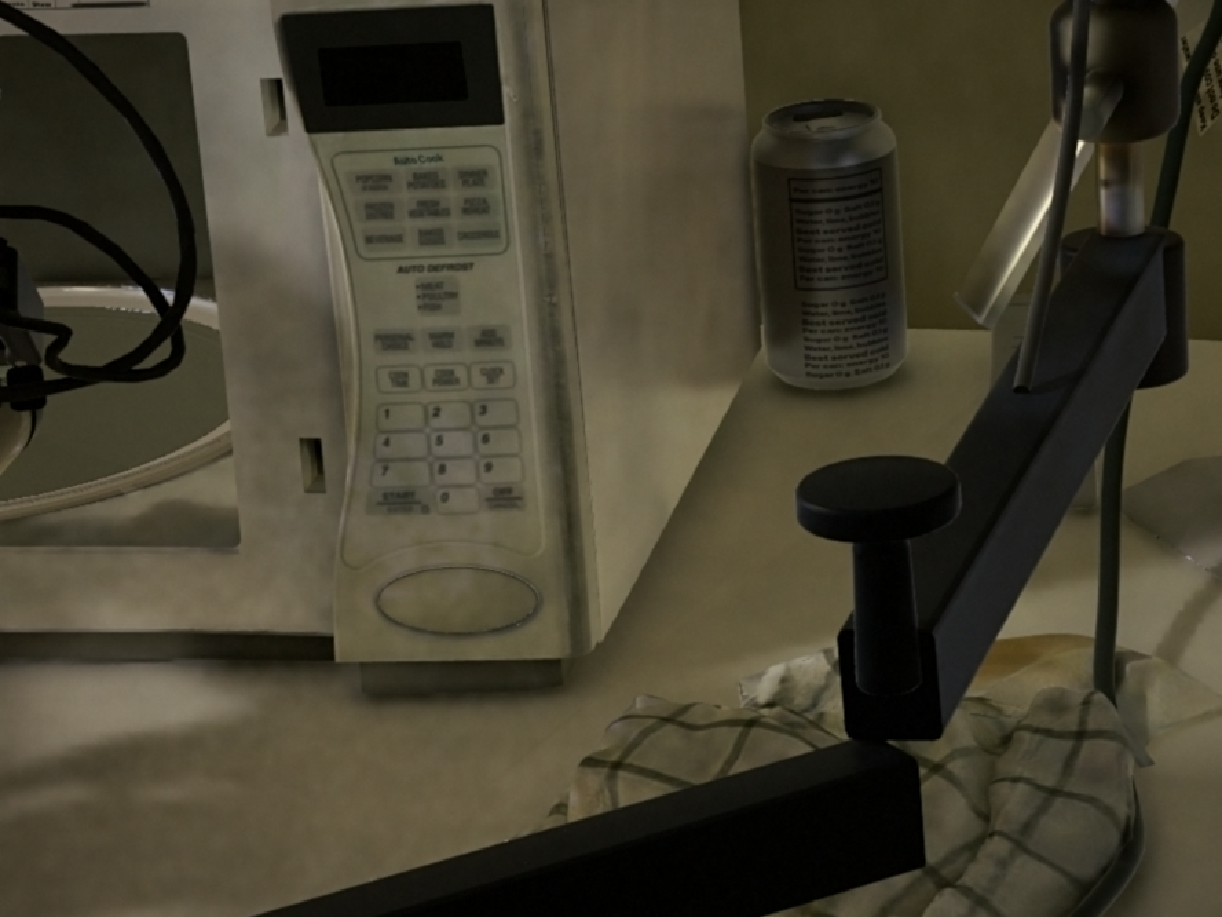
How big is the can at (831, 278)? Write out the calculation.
True size: about 13.4 cm
Edges: (820, 99), (838, 389)
Apparent size = sqrt((838 - 820)^2 + (389 - 99)^2) = 291 px
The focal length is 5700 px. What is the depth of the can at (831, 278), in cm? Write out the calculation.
Distance from the camera = focal length * true size / apparent size = 5700 * 13.4 / 291 = 262.5 cm
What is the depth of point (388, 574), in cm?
226.2
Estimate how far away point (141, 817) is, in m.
2.192
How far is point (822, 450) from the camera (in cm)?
252.3
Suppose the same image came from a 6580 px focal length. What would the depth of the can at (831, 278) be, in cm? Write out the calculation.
Distance from the camera = focal length * true size / apparent size = 6580 * 13.4 / 291 = 303.0 cm
